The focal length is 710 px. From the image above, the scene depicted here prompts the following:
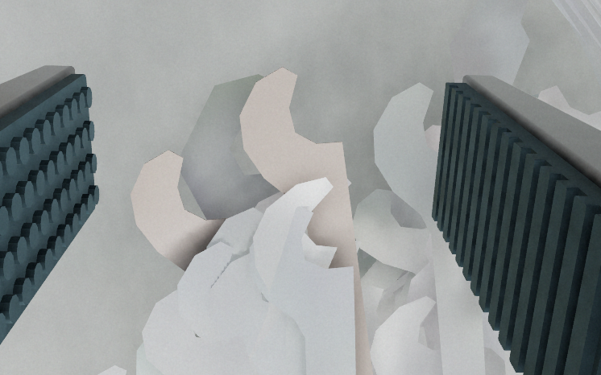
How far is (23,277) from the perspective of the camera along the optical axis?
82 mm

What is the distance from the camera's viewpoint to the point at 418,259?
0.208 metres

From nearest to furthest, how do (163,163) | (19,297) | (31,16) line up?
(19,297) < (163,163) < (31,16)

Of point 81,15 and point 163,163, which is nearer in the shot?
point 163,163

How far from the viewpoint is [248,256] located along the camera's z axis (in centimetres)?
17.0

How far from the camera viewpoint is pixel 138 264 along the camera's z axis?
0.261m

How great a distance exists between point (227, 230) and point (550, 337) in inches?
4.43

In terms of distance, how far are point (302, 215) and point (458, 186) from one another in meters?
0.070

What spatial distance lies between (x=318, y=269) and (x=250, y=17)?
0.358ft

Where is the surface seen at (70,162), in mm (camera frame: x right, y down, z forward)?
(-32, -3, 97)

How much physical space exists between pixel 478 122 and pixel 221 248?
0.091 m

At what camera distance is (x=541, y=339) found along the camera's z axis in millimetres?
68

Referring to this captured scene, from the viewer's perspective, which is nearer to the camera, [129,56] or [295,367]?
[295,367]

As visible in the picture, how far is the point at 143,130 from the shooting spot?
251 mm

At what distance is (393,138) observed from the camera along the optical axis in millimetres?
167

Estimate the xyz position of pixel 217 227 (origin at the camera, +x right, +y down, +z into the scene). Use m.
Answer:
(-0.020, 0.010, 0.174)

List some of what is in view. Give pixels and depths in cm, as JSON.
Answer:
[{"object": "white strip", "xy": [150, 208], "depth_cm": 17.1}]

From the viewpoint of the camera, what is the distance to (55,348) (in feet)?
0.880
